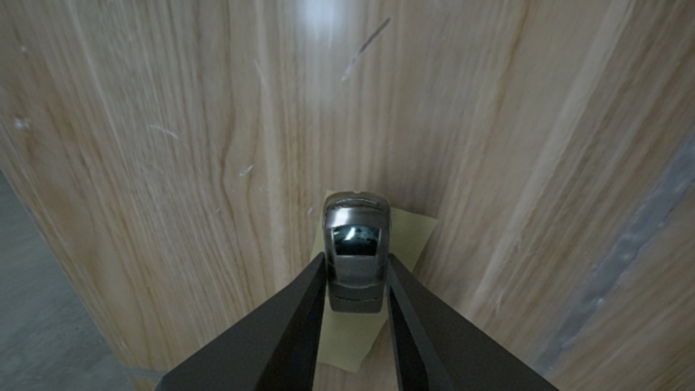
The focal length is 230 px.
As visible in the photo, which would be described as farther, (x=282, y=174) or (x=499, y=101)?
(x=282, y=174)

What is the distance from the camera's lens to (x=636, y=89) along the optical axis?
0.403 ft

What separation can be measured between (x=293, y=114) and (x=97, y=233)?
210mm

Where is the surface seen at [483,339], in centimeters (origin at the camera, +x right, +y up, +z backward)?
(3.1, -3.3, -5.3)

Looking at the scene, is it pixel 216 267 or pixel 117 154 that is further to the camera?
pixel 216 267

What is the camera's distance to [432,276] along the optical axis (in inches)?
7.48

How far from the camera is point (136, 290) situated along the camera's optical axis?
0.749 ft

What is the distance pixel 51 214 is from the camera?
19.3cm

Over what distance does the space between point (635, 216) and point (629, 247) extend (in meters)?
0.027

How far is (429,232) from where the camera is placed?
0.166 m

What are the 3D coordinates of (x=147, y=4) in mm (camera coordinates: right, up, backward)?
(-109, 103, -124)

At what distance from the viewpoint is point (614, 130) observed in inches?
5.21

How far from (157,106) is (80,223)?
141mm

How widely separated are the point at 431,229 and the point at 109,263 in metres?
0.291

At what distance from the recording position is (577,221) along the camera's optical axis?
159 mm

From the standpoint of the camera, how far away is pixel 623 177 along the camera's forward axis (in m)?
0.143
